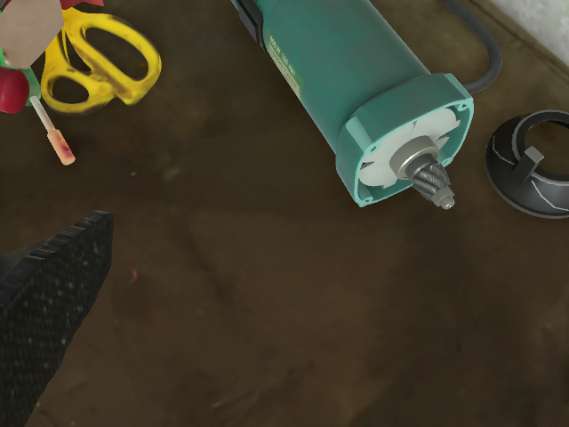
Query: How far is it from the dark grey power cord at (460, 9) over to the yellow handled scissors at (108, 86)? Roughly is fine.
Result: The estimated distance from the yellow handled scissors at (108, 86) to the dark grey power cord at (460, 9) is 0.24 m.
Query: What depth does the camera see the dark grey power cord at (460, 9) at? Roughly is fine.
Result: The estimated depth of the dark grey power cord at (460, 9) from the camera is 0.39 m.
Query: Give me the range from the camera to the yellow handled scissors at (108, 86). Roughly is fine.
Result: In camera coordinates, the yellow handled scissors at (108, 86) has a depth of 0.38 m.
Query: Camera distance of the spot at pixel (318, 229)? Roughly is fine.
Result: Relative to the camera, the spot at pixel (318, 229) sits at a depth of 0.34 m.
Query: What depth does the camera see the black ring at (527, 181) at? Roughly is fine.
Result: The depth of the black ring at (527, 181) is 0.33 m.
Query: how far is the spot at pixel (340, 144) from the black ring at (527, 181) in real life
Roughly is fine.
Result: The black ring at (527, 181) and the spot at pixel (340, 144) sit about 0.11 m from each other.
